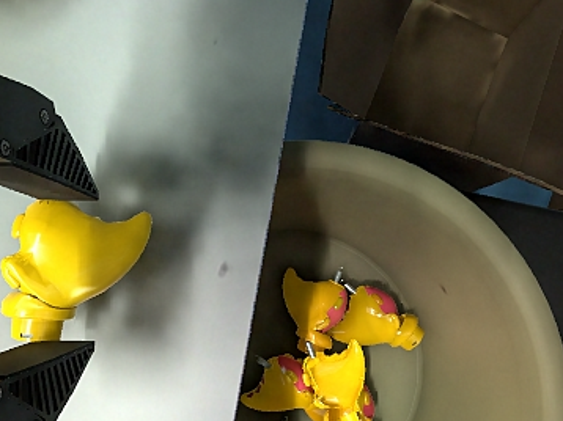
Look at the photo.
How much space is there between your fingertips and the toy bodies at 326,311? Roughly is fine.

about 9 in

